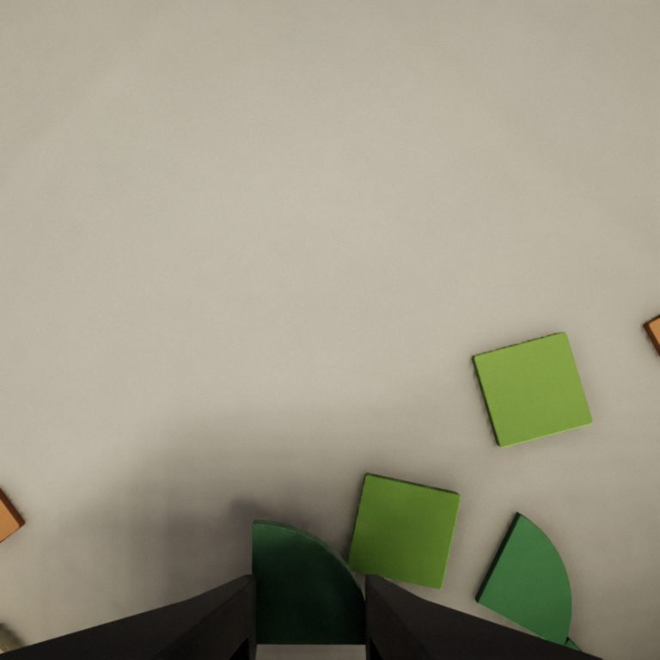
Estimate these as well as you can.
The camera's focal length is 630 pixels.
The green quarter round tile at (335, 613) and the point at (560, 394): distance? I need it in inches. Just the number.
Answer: 3.3
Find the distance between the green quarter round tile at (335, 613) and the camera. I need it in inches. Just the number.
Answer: 5.3
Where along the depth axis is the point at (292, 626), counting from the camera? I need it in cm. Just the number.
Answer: 13.4
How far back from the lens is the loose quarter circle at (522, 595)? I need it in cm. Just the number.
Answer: 16.8
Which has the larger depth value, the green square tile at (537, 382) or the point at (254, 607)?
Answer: green square tile at (537, 382)
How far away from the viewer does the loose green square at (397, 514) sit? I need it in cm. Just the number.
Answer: 16.9
